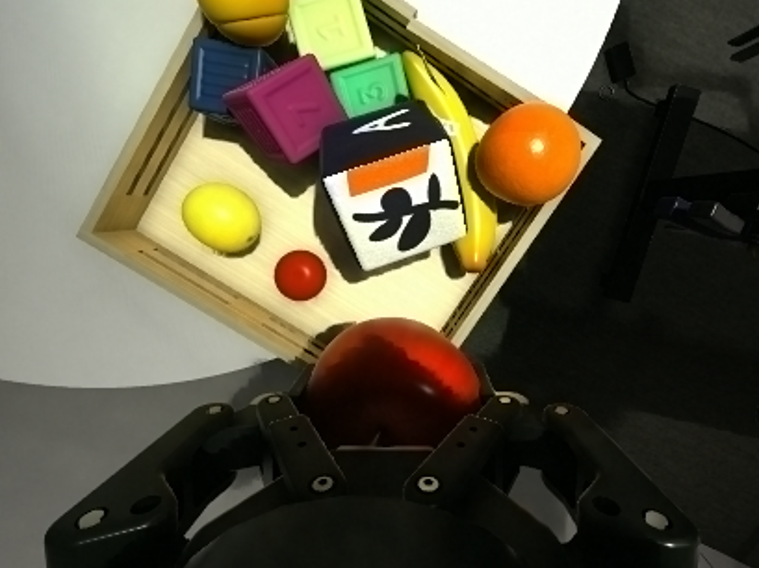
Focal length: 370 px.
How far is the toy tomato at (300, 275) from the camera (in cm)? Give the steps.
Actual size ~ 4.2 cm
Endpoints: (275, 275), (326, 275)
Apparent size = 326 - 275 = 51 px
Distance = focal length * actual size / apparent size = 370 * 4.2 / 51 = 30.5 cm
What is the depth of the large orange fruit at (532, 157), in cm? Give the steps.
Actual size ~ 6.7 cm
Endpoints: (495, 119), (564, 189)
Apparent size = sqrt((564 - 495)**2 + (189 - 119)**2) = 98 px
Distance = focal length * actual size / apparent size = 370 * 6.7 / 98 = 25.3 cm
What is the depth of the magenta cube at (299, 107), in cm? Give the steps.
Actual size ~ 6.8 cm
Endpoints: (250, 135), (333, 89)
Apparent size = sqrt((333 - 250)**2 + (135 - 89)**2) = 95 px
Distance = focal length * actual size / apparent size = 370 * 6.8 / 95 = 26.5 cm
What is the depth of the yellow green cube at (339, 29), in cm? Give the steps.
Actual size ~ 5.3 cm
Endpoints: (295, 43), (366, 22)
Apparent size = sqrt((366 - 295)**2 + (43 - 22)**2) = 74 px
Distance = focal length * actual size / apparent size = 370 * 5.3 / 74 = 26.5 cm
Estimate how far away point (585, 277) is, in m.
1.105
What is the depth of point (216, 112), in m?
0.274
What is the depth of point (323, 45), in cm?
26.8
